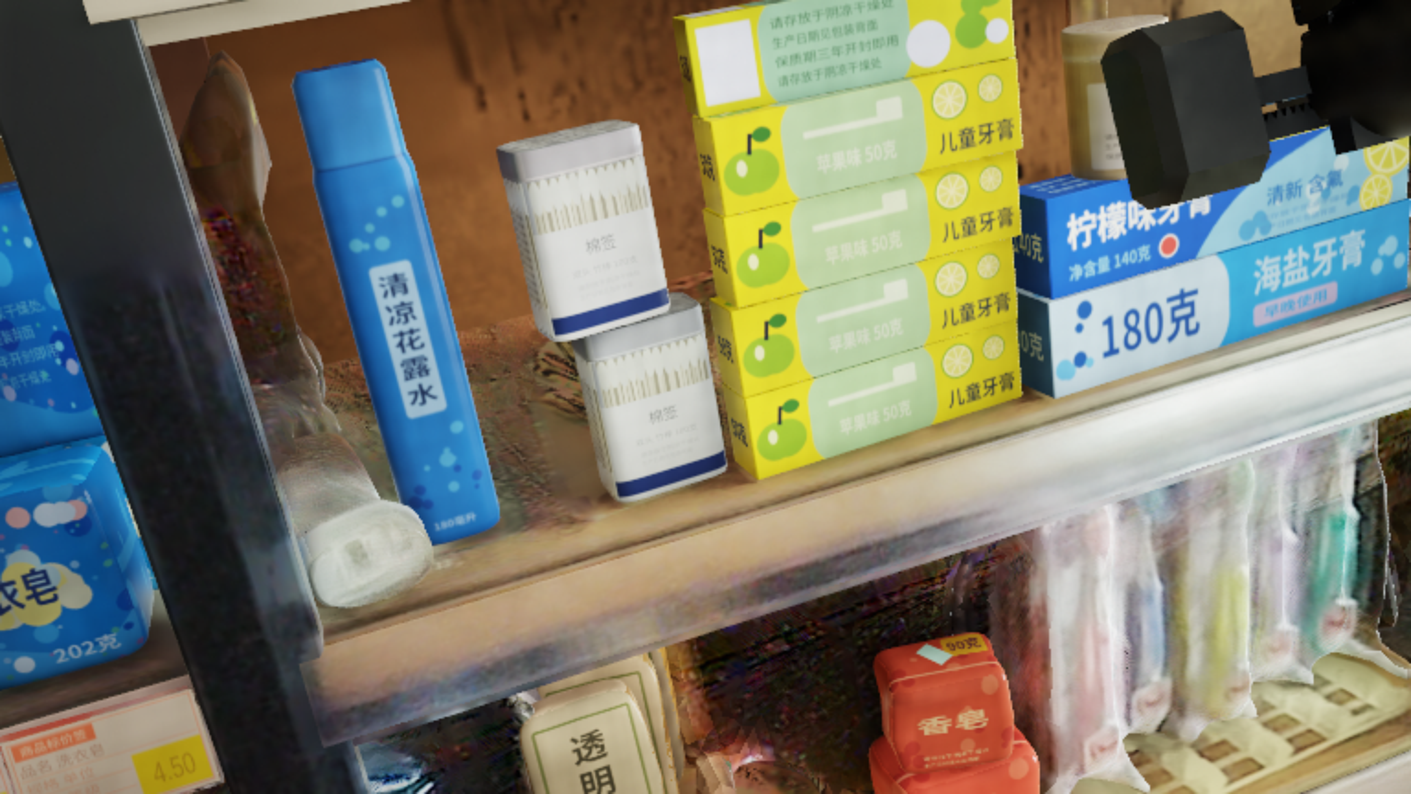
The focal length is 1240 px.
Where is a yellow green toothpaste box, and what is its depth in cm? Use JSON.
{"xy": [805, 160], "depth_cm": 53.7}
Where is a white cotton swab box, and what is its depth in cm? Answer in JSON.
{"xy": [669, 431], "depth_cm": 57.1}
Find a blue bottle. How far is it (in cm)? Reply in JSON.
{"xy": [395, 320], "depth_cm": 52.7}
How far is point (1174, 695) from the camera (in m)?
0.752
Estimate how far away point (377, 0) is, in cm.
43.9
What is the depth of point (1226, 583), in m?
0.724
